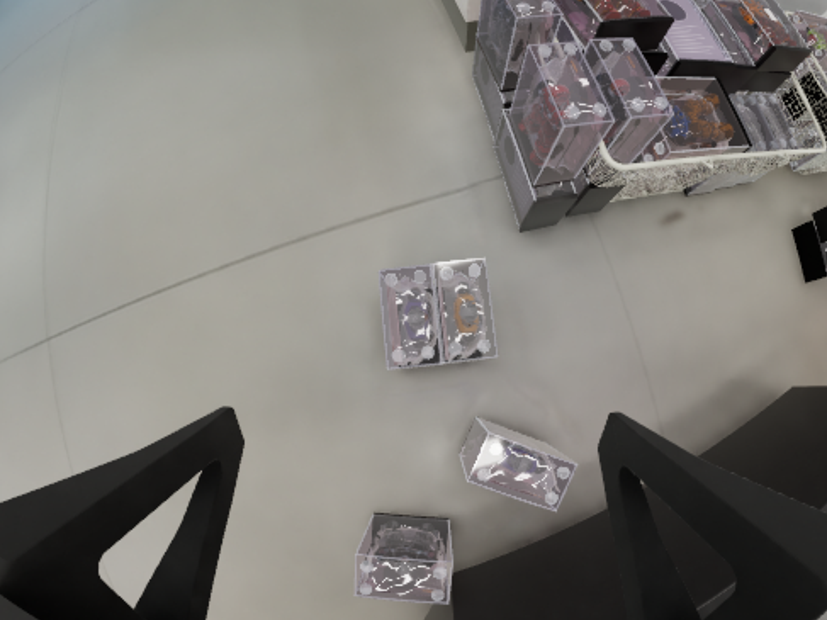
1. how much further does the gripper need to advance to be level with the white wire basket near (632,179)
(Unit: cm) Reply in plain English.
Along the gripper's pointing direction, the white wire basket near (632,179) lies ahead of the fingertips by 31.3 cm.
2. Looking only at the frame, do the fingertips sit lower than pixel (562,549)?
No.
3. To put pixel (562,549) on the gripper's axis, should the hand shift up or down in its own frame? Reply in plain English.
In the gripper frame, the vertical direction toward pixel (562,549) is down.
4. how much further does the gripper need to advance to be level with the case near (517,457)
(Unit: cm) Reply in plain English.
Along the gripper's pointing direction, the case near (517,457) lies ahead of the fingertips by 15.9 cm.
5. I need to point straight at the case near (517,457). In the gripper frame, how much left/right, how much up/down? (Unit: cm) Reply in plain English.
The in-plane displacement from the gripper axis to the case near (517,457) amounts to 7.7 cm to the right and 18.7 cm down.
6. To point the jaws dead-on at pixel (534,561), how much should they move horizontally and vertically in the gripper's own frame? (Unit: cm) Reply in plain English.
To center pixel (534,561) on the tool axis, the gripper moves 10.6 cm to the right and 29.8 cm down.
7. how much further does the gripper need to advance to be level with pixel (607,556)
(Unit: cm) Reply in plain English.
Along the gripper's pointing direction, pixel (607,556) lies ahead of the fingertips by 8.9 cm.
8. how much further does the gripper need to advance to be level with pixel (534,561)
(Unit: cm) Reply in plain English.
Along the gripper's pointing direction, pixel (534,561) lies ahead of the fingertips by 11.8 cm.
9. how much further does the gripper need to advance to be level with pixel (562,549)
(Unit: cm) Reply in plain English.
Along the gripper's pointing direction, pixel (562,549) lies ahead of the fingertips by 12.3 cm.
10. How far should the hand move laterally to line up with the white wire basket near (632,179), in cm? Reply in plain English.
Relative to the jaws, the side-to-side position of the white wire basket near (632,179) is 20.4 cm to the right.
